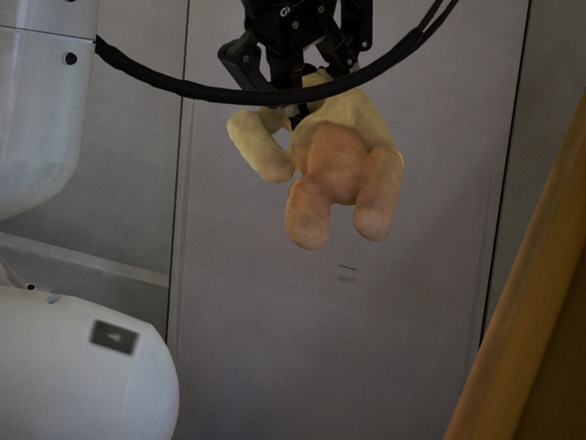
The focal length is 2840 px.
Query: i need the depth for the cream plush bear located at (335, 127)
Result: roughly 2.16 metres
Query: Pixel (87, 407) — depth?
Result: roughly 1.50 metres
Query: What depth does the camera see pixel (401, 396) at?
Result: roughly 2.99 metres
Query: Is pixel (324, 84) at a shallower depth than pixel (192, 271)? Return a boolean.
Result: true
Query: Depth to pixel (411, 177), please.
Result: roughly 2.84 metres
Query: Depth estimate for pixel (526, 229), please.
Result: roughly 2.97 metres
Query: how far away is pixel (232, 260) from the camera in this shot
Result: roughly 2.97 metres
